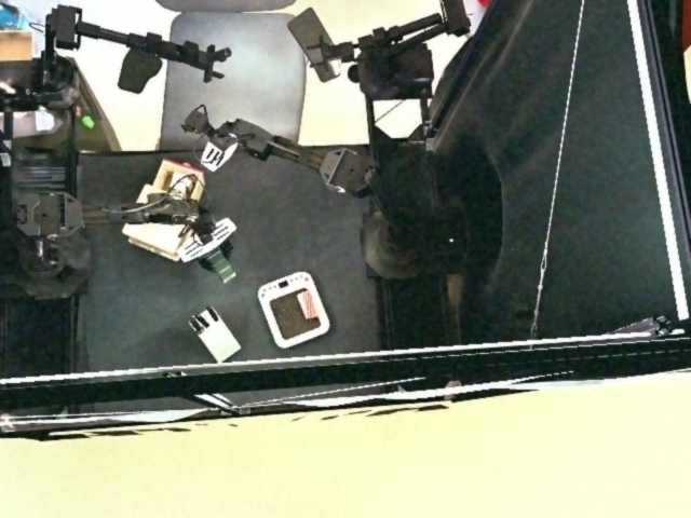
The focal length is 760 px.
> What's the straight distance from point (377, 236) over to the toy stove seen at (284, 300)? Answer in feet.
about 1.0 ft
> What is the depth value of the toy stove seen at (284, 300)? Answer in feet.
about 6.8 ft
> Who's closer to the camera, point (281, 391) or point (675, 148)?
point (675, 148)
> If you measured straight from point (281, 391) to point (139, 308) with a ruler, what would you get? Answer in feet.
about 1.5 ft
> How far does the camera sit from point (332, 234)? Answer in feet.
about 7.1 ft
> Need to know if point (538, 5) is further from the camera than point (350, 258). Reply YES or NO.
NO
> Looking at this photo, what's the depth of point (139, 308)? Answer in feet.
about 6.8 ft
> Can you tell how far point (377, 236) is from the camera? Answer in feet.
about 6.8 ft
